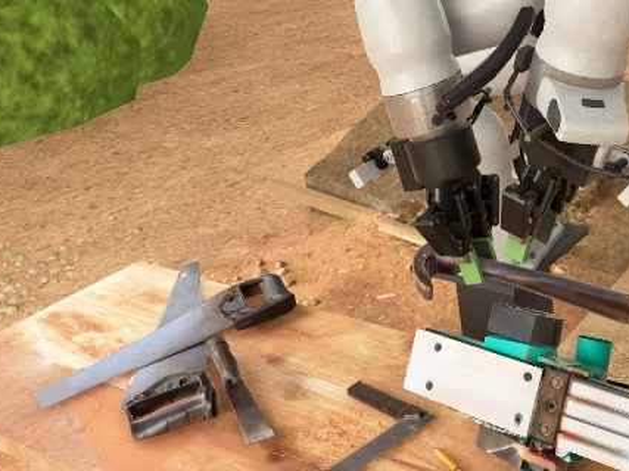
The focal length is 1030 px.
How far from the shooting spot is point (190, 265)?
6.075 ft

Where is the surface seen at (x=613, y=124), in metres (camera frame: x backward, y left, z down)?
(-0.916, -0.268, -0.100)

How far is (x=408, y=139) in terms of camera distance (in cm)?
110.8

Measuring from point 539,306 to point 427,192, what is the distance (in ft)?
2.246

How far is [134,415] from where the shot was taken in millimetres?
1404

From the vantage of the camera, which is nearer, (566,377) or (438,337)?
(566,377)

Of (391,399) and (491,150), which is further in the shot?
(491,150)

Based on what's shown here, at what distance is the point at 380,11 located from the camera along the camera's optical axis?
1.035 meters

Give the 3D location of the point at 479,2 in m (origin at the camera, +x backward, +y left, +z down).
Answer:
(-1.074, -0.173, -0.245)

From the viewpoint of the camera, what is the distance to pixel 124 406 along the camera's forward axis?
4.608 feet

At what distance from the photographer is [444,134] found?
1077 mm

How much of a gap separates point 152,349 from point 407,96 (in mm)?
686

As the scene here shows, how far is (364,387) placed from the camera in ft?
4.491

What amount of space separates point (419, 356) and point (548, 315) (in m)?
0.163

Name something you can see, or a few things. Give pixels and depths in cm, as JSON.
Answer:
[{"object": "try square", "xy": [358, 458], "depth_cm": 123.6}, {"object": "hand saw", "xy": [180, 376], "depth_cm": 145.6}, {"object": "chisel", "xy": [215, 352], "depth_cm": 149.1}, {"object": "teal electric hand planer", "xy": [617, 415], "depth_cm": 106.6}]

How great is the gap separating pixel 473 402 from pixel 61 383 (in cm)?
65.5

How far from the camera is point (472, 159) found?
1088 millimetres

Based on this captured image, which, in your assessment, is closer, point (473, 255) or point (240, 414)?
point (473, 255)
